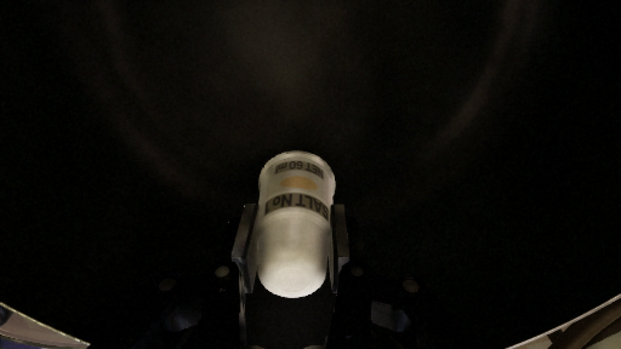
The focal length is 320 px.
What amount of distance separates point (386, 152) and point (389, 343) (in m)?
0.103

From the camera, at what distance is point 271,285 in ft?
0.429

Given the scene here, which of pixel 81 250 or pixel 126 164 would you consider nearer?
pixel 81 250

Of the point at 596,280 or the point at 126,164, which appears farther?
the point at 126,164

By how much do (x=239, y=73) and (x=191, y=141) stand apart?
5.2 cm

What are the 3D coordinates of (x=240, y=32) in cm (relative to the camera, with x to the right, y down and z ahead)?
(-3.4, -7.0, 15.7)

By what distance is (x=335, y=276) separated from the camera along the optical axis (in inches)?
5.12

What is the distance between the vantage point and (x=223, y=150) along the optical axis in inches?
7.56

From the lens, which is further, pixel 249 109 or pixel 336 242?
pixel 249 109

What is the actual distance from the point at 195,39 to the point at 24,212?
0.343ft

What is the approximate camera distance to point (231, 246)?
134 mm

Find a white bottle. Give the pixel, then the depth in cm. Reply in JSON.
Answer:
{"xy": [294, 222], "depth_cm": 13.5}

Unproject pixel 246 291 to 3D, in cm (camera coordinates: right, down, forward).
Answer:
(-2.7, 4.9, 13.4)

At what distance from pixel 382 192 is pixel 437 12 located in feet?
0.340

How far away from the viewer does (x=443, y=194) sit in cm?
18.7

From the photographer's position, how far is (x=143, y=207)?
0.563 ft

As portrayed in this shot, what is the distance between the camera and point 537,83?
153 mm

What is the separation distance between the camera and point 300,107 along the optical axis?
17.7 cm
